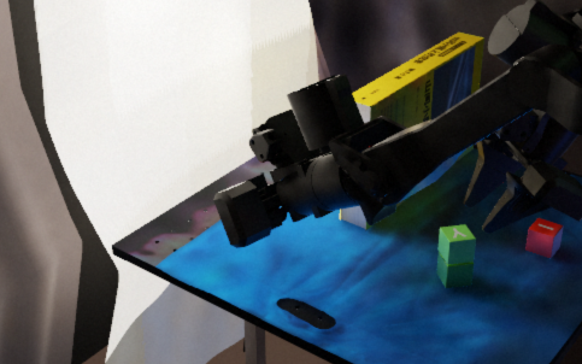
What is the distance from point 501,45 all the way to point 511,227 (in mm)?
300

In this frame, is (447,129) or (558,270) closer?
(447,129)

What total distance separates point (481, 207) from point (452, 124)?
414 millimetres

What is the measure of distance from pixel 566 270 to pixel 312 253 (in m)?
0.284

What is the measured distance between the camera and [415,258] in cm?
104.5

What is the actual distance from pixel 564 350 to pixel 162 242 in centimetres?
46.6

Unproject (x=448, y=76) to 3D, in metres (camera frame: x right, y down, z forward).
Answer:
(0.201, -0.135, 1.145)

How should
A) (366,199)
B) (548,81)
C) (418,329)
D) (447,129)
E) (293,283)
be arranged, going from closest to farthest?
(548,81), (447,129), (366,199), (418,329), (293,283)

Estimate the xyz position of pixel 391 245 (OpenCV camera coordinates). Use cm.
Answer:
(11.8, 7.4, 106.9)

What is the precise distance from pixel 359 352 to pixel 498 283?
0.648ft

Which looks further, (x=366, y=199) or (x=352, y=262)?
(x=352, y=262)

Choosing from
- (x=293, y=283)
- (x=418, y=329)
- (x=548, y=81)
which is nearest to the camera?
(x=548, y=81)

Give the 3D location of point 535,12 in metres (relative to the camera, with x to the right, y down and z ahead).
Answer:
(0.235, -0.163, 0.866)

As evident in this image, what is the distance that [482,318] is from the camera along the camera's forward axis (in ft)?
3.122

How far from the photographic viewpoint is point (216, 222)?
1116 millimetres

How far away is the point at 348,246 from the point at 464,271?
144 mm

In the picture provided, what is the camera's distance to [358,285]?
3.277 ft

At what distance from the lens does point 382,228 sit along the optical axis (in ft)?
3.611

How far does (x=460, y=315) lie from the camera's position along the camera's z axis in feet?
3.138

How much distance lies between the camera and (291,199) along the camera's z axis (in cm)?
93.4

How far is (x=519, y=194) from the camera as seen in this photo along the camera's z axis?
916mm

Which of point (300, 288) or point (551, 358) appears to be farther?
point (300, 288)

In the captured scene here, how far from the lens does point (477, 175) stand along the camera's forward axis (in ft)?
3.223
